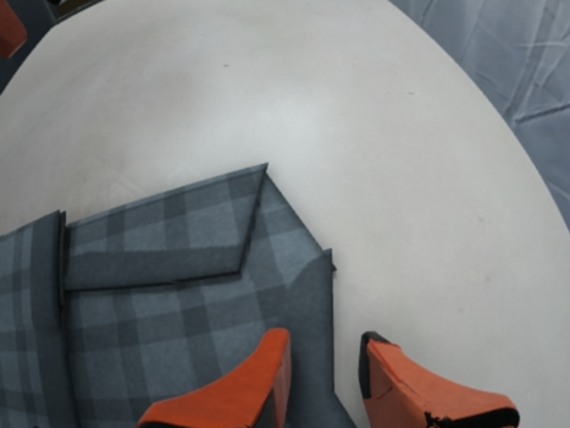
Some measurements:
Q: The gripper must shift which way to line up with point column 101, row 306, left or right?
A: Left
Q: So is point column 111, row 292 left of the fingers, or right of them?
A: Left
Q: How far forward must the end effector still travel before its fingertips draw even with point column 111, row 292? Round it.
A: About 2 cm
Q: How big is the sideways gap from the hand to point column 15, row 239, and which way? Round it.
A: 21 cm left
